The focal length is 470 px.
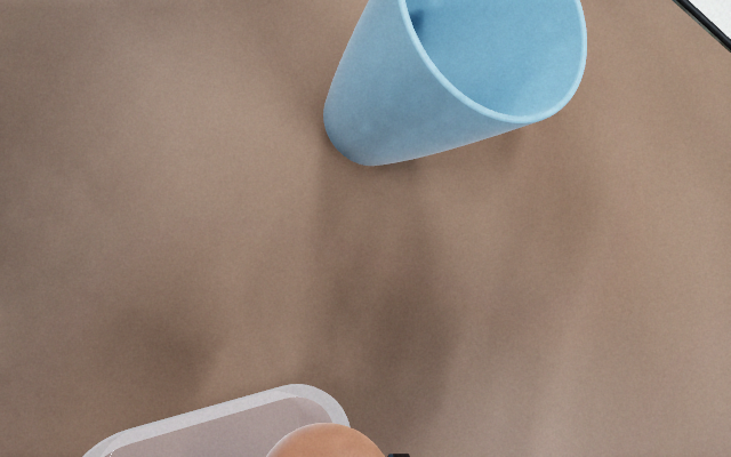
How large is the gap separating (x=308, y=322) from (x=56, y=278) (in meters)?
0.108

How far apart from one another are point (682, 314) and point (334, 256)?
0.274m

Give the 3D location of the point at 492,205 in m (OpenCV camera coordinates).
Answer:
(0.078, -0.014, 0.287)

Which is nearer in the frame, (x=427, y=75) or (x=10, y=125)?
(x=427, y=75)

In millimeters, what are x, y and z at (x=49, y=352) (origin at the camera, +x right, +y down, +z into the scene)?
(-125, 49, 186)

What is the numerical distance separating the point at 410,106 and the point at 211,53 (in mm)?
119

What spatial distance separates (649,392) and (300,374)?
24.6cm

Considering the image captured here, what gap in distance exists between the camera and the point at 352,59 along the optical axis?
0.185 meters

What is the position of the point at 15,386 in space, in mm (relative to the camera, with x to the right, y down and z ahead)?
(-134, 60, 180)

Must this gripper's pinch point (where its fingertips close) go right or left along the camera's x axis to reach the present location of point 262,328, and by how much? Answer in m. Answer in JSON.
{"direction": "left", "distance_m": 0.035}

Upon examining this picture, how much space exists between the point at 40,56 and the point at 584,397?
13.44 inches

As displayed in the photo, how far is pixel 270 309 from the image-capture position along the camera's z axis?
0.733 ft

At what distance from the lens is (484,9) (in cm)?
20.3

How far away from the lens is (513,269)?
11.28 inches

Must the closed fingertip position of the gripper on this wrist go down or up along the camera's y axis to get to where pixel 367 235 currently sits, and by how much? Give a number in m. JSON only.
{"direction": "up", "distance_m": 0.077}

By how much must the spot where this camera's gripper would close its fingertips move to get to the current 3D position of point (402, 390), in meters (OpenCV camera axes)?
(0.032, 0.003, 0.097)

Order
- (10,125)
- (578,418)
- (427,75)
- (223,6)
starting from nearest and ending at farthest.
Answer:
1. (427,75)
2. (10,125)
3. (223,6)
4. (578,418)

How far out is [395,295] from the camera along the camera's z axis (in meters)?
0.251

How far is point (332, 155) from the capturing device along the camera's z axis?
0.248 meters

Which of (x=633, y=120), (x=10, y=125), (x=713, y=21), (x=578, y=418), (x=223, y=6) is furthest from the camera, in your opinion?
(x=713, y=21)

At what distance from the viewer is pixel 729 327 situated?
0.366 metres

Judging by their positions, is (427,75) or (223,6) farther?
(223,6)

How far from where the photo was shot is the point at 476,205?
282mm

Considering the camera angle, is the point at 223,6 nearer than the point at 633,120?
Yes

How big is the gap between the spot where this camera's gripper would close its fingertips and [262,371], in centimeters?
7.9

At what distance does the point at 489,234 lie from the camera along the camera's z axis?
0.927 feet

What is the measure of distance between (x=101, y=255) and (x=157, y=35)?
10.4 cm
